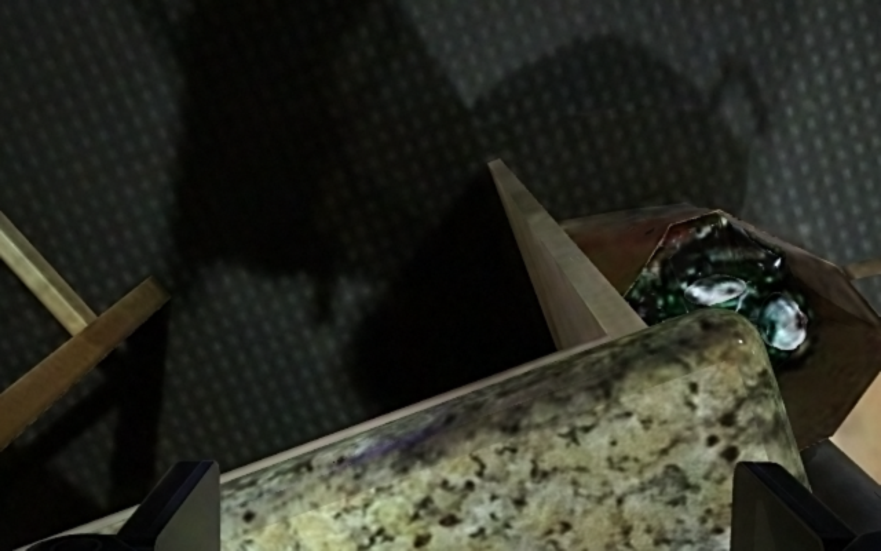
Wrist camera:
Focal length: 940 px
Q1. How far apart are the jaw tips and pixel x=592, y=429, in inches? Roughly is fine. Answer in JSON.
A1. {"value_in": 7}

Q2. distance camera pixel x=421, y=524
Measure in inches. Roughly is fine. Answer in JSON.
A2. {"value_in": 14}

Q3. how far should the hand go to the side and up or down to be in front of pixel x=421, y=524
Measure in inches. Roughly is fine. Answer in JSON. Positive means right and up.
A3. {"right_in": -1, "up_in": -3}

Q4. If I'm the end effector, what's the offset to pixel x=417, y=513 from my fingertips, in inches? Roughly is fine. Answer in JSON. Use signs: + is right and up and forward.
A4. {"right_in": -1, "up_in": -3, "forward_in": 7}

